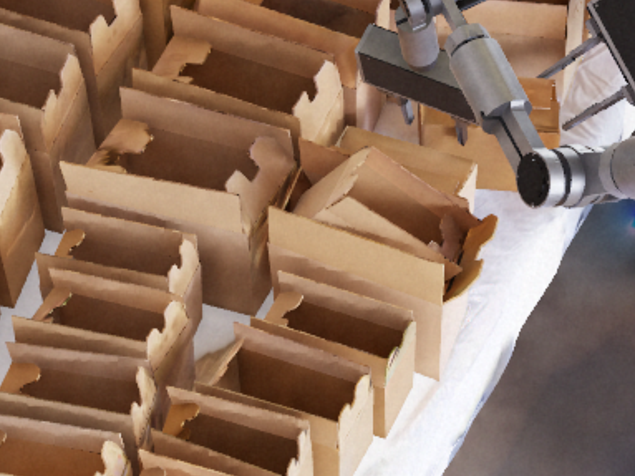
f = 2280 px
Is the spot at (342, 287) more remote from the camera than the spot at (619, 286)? no
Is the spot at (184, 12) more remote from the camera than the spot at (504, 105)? yes
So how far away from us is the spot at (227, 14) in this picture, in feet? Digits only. 9.4
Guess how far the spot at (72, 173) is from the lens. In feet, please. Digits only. 8.8
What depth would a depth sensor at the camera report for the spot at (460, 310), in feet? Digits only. 9.1
